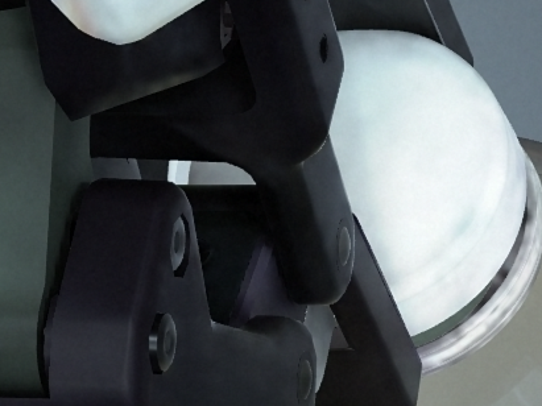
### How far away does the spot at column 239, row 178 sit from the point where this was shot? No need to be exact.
I'd estimate 58 centimetres.

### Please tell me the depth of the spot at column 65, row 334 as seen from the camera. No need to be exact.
Roughly 48 centimetres.

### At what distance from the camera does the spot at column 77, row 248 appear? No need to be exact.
The spot at column 77, row 248 sits about 48 centimetres away.

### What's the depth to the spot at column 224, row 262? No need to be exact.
Approximately 53 centimetres.

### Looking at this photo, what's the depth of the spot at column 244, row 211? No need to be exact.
54 centimetres.

